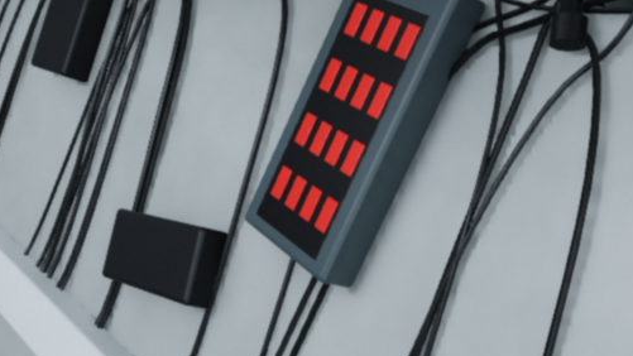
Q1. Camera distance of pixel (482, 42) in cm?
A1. 55.0 cm.

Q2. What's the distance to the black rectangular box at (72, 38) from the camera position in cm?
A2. 90.3 cm.

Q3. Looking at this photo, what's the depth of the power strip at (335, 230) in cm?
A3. 57.2 cm.

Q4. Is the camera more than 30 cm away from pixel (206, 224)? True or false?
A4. True.

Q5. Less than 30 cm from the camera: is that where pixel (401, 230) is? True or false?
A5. False.

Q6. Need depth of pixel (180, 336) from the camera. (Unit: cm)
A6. 71.5 cm.

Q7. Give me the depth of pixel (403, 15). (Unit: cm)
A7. 57.0 cm.

